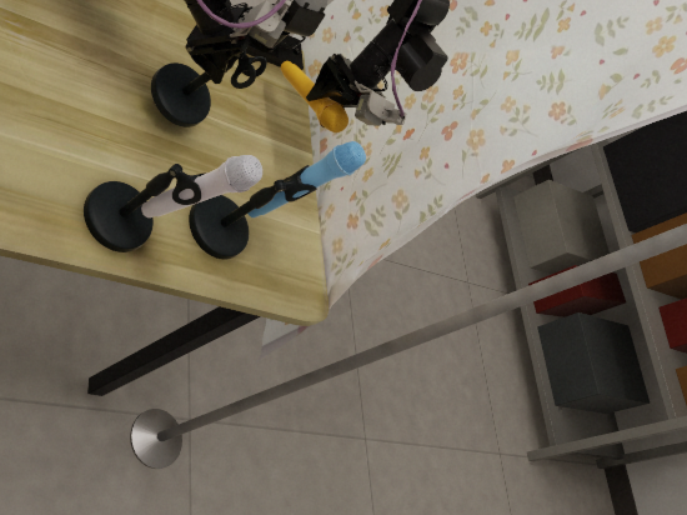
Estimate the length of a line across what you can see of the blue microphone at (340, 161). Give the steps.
Physical span ≈ 9.9 cm
Opposite edges: (311, 184), (362, 146)
Span in the image = √((362 − 311)² + (184 − 146)²) = 64 px
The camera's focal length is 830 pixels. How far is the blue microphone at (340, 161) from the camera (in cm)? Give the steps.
Depth = focal length × physical span ÷ span in the image = 830 × 9.9 ÷ 64 = 128.4 cm
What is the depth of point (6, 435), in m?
1.786
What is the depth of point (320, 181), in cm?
126.8
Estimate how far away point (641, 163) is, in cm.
277.6
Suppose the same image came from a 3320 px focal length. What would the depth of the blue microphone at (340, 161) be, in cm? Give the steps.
Depth = focal length × physical span ÷ span in the image = 3320 × 9.9 ÷ 64 = 513.6 cm
